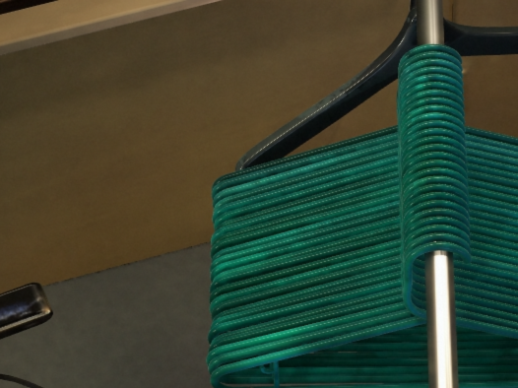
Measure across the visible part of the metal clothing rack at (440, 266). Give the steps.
Actual size ≈ 2.6 cm
Edges: (427, 338), (456, 337)
Size in the image = √((456 − 427)² + (338 − 337)²) = 29 px
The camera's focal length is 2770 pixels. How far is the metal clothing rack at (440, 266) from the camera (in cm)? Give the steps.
Distance = focal length × actual size / size in the image = 2770 × 2.6 / 29 = 248.3 cm
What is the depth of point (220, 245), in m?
2.696
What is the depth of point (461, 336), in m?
2.670
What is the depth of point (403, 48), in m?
2.751
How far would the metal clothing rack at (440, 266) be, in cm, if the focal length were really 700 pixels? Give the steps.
Distance = focal length × actual size / size in the image = 700 × 2.6 / 29 = 62.8 cm
